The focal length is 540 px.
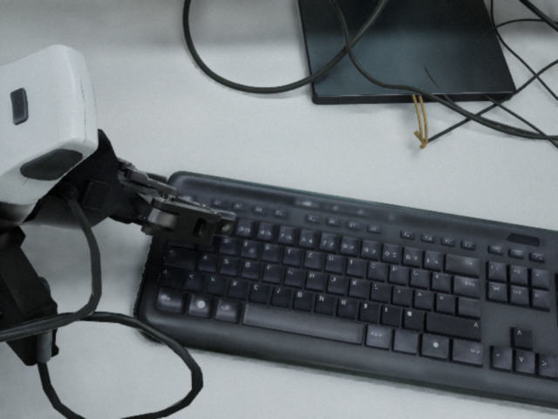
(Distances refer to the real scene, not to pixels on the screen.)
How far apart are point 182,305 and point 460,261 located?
9.77 inches

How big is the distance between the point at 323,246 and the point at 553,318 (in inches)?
8.25

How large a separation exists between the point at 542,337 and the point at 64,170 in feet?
1.33

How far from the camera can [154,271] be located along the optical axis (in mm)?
467

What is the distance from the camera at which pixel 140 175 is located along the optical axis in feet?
1.30

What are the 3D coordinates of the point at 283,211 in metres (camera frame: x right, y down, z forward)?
(0.004, 0.002, 0.496)

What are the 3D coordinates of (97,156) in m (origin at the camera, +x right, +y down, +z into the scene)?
(-0.120, -0.035, 0.357)

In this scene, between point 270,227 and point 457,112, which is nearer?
point 270,227

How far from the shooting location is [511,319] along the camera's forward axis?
46.8 cm

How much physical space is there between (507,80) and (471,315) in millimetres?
305

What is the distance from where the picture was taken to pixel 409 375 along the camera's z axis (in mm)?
445

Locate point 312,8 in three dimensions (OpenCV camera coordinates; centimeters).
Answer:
(4.1, -24.5, 65.6)

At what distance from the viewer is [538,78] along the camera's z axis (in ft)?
2.10

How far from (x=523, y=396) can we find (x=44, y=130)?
0.41 metres

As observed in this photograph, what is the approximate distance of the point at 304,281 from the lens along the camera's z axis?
471mm

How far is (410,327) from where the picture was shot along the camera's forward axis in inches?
17.93

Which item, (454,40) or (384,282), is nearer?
(384,282)

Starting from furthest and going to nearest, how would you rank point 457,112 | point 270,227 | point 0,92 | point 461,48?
point 461,48 > point 457,112 > point 270,227 > point 0,92

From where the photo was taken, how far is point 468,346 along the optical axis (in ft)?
1.48

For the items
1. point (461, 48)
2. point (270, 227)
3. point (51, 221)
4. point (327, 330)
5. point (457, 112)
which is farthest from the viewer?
point (461, 48)

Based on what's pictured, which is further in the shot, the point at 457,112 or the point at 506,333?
the point at 457,112

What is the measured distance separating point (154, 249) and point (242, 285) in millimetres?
85

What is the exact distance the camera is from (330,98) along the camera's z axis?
59.0cm
